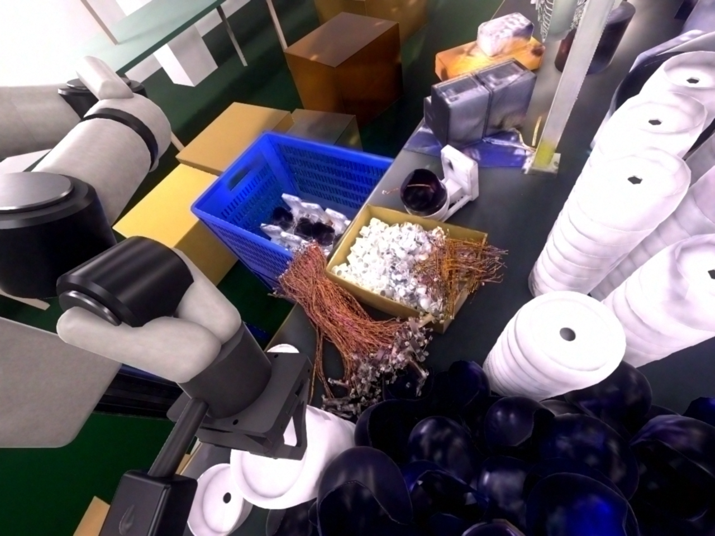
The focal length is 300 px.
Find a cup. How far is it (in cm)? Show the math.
Position in the image: (547, 309)
Edges: (530, 376), (602, 304)
Size in pixels = sqrt((602 - 530)^2 + (376 - 304)^2) = 102 px
Real size ≈ 11.2 cm
Distance from the camera = focal length * real size / size in pixels = 300 * 11.2 / 102 = 32.9 cm
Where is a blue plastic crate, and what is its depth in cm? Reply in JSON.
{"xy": [268, 259], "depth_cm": 111.6}
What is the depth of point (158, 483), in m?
0.163
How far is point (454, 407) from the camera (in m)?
0.498
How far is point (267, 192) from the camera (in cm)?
136.1
